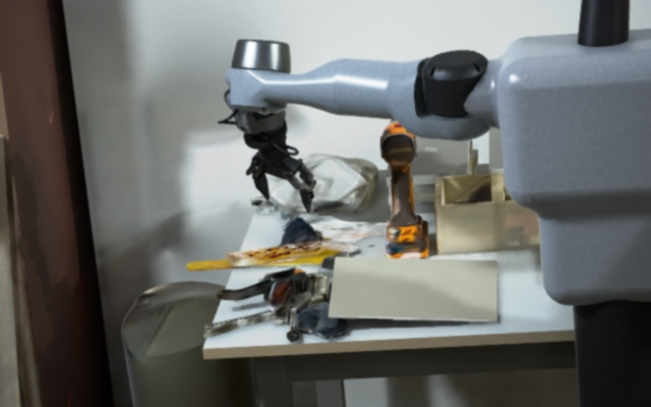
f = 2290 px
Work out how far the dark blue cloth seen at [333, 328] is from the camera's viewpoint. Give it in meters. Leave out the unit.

3.64

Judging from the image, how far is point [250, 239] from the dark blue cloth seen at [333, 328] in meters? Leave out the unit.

0.54

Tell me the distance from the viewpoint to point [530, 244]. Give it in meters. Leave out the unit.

3.95

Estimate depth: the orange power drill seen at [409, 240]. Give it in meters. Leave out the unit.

3.95

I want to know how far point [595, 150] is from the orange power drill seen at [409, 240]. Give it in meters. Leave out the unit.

0.73

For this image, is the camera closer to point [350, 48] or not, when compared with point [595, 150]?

No.

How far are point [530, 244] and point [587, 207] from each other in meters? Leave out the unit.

0.64

